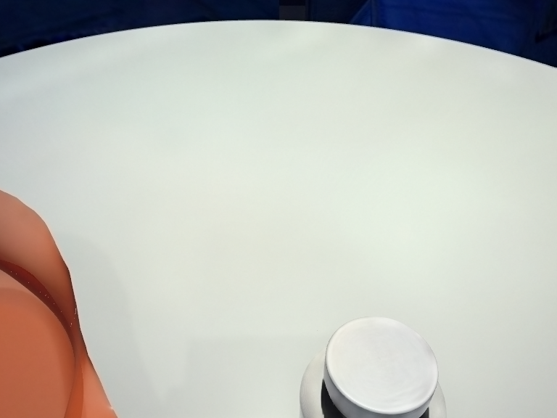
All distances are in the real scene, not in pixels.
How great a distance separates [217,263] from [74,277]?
9.4 centimetres

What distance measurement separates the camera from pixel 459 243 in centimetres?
36.6

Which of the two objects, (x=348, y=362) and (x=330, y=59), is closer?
(x=348, y=362)

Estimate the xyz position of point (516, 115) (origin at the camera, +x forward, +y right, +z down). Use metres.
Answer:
(0.480, 0.207, -0.081)

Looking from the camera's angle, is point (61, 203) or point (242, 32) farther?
point (242, 32)

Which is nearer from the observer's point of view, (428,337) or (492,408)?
(492,408)

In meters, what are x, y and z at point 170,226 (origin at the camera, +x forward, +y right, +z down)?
(0.375, -0.077, 0.012)

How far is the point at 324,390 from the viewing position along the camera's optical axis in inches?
8.03

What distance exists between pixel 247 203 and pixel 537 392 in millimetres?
215

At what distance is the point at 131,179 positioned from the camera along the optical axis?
413mm

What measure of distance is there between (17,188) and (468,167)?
0.35 metres

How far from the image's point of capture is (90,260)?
35.0 cm

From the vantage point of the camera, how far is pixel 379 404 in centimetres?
17.9

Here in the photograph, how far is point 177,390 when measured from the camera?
0.929 ft

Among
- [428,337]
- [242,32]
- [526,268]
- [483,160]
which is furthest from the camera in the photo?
[242,32]

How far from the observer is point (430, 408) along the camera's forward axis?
0.656 ft

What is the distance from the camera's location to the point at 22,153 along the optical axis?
17.22 inches

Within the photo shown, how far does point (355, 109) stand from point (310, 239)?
0.17m

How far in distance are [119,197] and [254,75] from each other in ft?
0.68

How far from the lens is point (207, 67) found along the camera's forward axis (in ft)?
1.79

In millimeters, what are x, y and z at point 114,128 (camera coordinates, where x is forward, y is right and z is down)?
(465, -147, -72)

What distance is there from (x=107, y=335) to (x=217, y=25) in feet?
1.40

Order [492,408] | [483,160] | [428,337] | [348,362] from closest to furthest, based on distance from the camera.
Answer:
[348,362] → [492,408] → [428,337] → [483,160]
